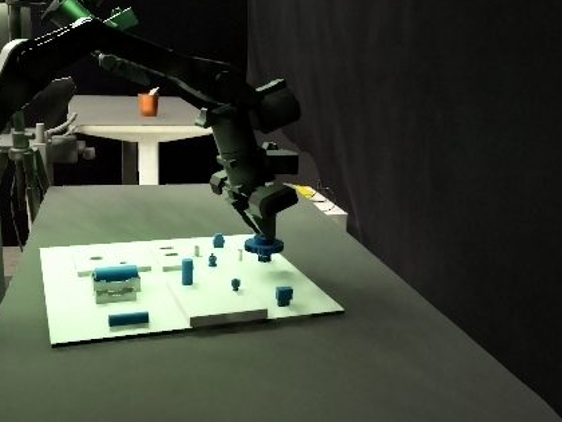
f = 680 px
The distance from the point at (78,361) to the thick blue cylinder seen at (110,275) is 20 centimeters.
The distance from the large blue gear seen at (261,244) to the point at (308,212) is 45 centimeters.
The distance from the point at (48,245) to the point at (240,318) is 47 centimeters.
